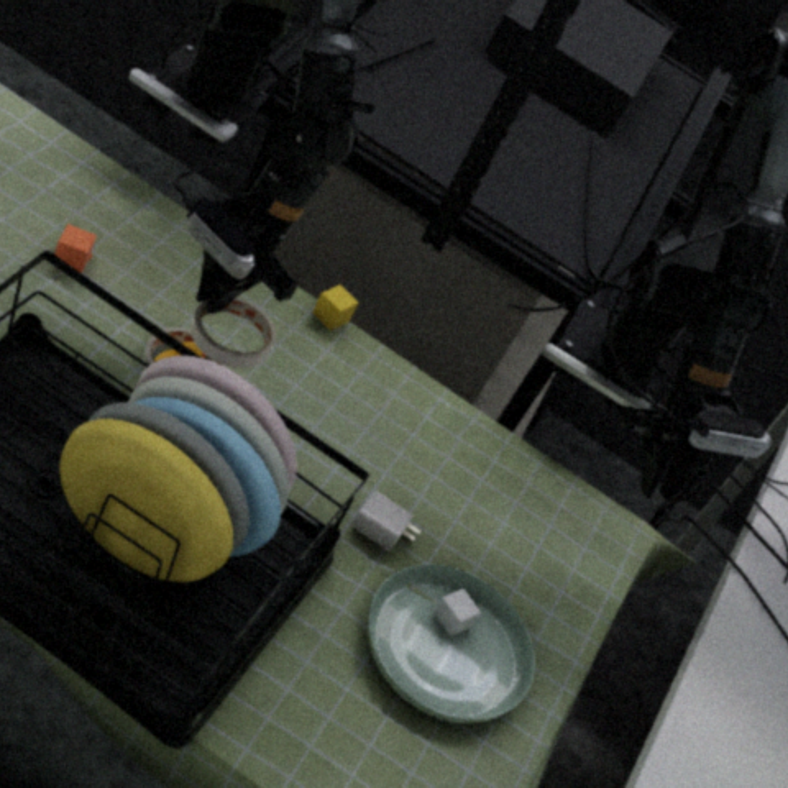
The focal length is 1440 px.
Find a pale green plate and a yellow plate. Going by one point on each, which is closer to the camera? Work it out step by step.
Pale green plate: at (406, 621), depth ≈ 148.7 cm
Yellow plate: at (207, 545), depth ≈ 129.5 cm
Comparison: 129.5 < 148.7
Closer: yellow plate
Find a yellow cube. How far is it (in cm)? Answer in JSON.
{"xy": [339, 306], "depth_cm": 172.0}
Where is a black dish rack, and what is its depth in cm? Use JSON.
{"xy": [77, 580], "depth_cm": 122.3}
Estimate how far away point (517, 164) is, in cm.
201.1
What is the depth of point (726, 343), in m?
1.518
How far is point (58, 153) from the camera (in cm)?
175.3
